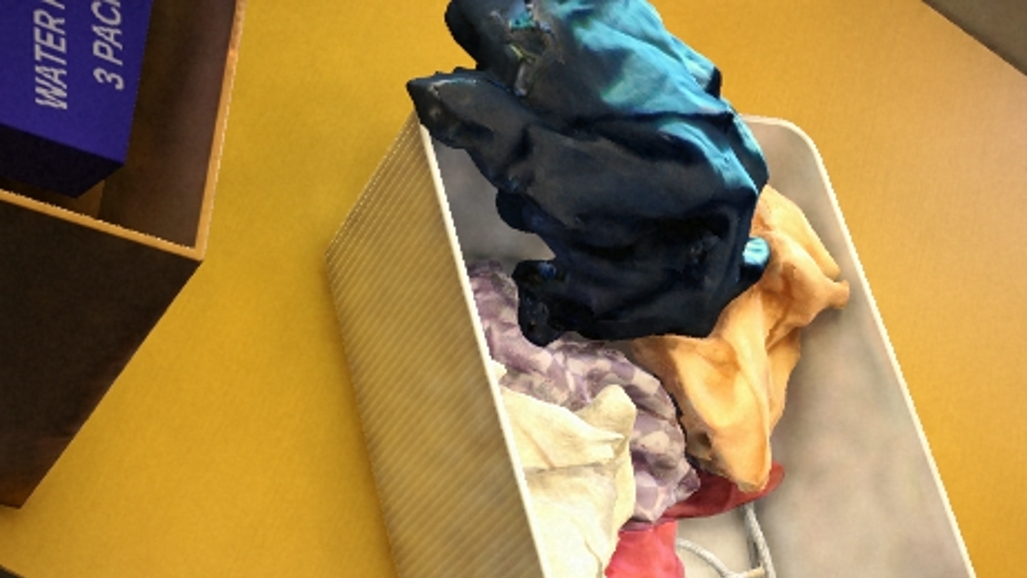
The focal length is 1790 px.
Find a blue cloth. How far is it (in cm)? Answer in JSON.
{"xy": [601, 110], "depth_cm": 97.4}
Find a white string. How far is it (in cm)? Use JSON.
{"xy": [759, 543], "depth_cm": 116.2}
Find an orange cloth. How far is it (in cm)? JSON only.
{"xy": [725, 392], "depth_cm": 108.0}
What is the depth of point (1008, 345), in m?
1.428
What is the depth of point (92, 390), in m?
0.822
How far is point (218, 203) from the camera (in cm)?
108.9
